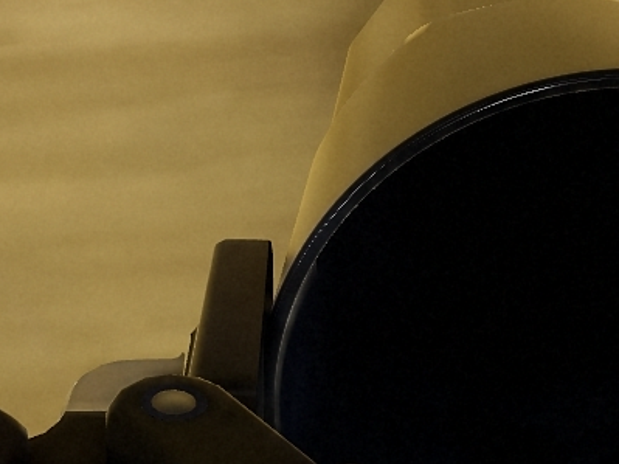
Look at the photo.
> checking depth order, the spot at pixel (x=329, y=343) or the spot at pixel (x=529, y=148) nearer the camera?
the spot at pixel (x=329, y=343)
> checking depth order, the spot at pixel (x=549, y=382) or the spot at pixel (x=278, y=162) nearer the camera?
the spot at pixel (x=549, y=382)
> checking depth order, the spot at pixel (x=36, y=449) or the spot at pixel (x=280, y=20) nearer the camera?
the spot at pixel (x=36, y=449)
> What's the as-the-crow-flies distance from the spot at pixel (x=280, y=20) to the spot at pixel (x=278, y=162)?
3.1 cm
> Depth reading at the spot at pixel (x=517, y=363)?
21.1 cm
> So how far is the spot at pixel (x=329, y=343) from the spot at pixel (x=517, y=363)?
4.0 cm
